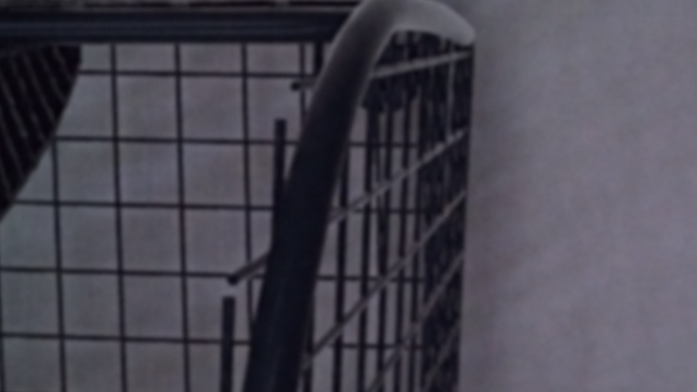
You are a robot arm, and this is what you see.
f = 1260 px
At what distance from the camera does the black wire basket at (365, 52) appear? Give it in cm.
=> Roughly 11.3 centimetres from the viewpoint.
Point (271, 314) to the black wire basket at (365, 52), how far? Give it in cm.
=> Roughly 2.9 centimetres.
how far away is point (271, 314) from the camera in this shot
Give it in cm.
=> 9.5 centimetres.
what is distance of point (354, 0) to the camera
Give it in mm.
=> About 154 millimetres.
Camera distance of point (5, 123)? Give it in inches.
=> It's roughly 6.7 inches from the lens.
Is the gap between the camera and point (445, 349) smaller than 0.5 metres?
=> Yes.
